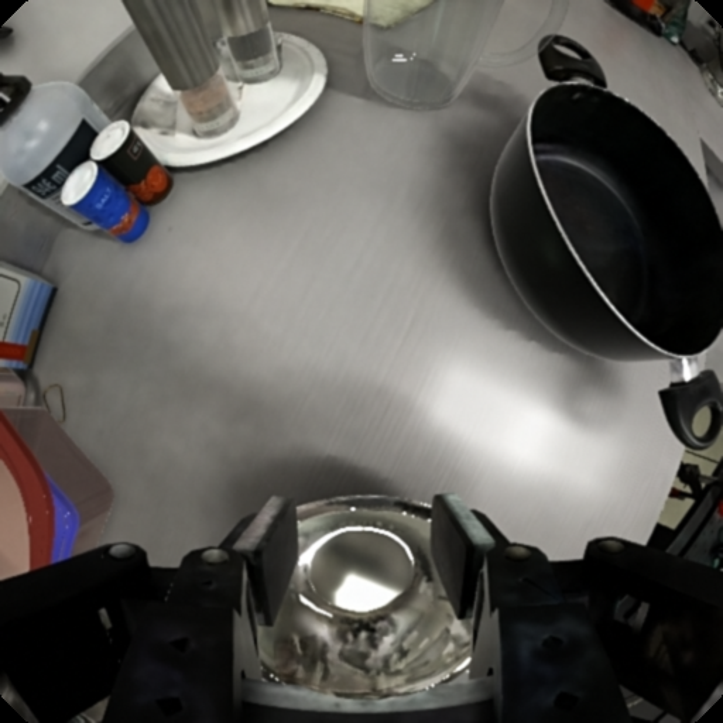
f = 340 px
The distance from the camera to the blue salt shaker seen at (81, 189) is 17.3 cm.
Ranking the clear pitcher seen at (429, 34) and the black pot seen at (588, 175) by depth, the farther comes out as the black pot.
From the look of it, the grinder seen at (208, 113) is 23.5 cm from the camera.
In camera coordinates, the black pepper shaker seen at (127, 168) has a depth of 20.1 cm.
